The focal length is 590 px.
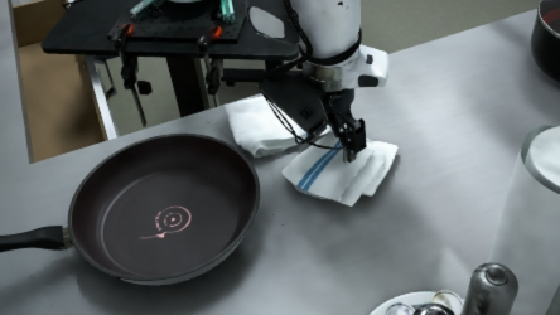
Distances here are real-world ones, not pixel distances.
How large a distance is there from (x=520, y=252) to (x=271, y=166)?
18.94 inches

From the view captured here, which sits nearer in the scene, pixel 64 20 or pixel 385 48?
pixel 64 20

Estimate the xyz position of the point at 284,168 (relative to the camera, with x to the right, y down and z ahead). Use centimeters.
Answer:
(0.8, 1.9, 107.8)

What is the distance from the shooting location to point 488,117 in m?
1.133

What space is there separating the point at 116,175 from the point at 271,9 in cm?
43.5

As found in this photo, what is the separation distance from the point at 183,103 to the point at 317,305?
0.793m

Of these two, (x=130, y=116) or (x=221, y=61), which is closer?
(x=221, y=61)

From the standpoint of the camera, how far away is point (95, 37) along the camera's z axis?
4.497ft

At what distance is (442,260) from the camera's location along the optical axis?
0.914 metres

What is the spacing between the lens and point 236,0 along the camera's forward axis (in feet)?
4.637

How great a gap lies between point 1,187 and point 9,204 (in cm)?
5.3

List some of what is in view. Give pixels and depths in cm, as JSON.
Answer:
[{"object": "frying pan", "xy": [188, 211], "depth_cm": 101.3}, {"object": "black cooking pot", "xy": [551, 49], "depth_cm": 114.3}, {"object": "silver grinder", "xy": [484, 286], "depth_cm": 63.0}]

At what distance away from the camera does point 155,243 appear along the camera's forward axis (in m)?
0.968

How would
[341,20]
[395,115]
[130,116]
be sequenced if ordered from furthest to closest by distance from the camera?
[130,116] > [395,115] > [341,20]

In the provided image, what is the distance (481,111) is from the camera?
3.765ft

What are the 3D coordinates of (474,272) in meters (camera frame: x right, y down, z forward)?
(0.213, 0.126, 0.648)

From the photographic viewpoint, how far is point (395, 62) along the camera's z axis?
1.279 meters

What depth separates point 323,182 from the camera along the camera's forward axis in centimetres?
100.1
